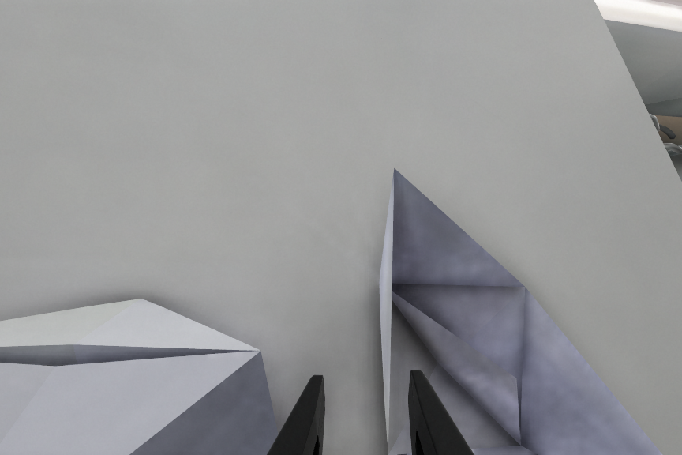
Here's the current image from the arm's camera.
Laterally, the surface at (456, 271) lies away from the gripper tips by 4.5 cm to the right.
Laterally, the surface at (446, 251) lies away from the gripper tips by 3.7 cm to the right.
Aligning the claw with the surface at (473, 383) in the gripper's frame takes 4.8 cm to the right and 4.5 cm down.
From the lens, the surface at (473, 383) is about 15.6 cm away.
